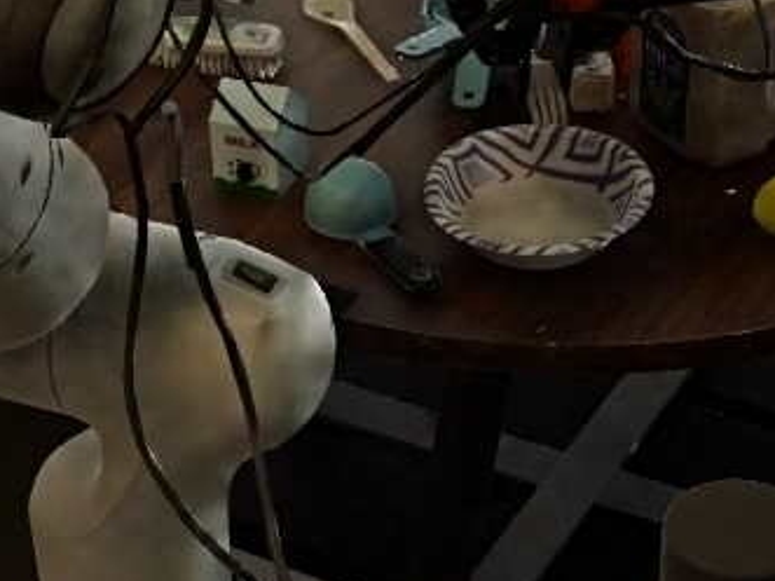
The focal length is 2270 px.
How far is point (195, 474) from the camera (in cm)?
118.1
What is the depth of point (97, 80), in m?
0.880
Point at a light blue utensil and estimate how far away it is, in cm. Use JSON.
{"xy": [359, 195], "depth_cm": 149.5}
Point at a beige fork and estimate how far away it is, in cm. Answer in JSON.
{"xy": [539, 78], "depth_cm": 145.2}
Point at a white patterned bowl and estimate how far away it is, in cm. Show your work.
Pixel: (527, 200)
Edges: (423, 196), (652, 196)
Span in the image = 652 - 423 = 229 px
True span ≈ 14.7 cm
Distance from the camera = focal length × true span / span in the image = 2270 × 14.7 / 229 = 145.7 cm
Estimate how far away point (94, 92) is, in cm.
88.6
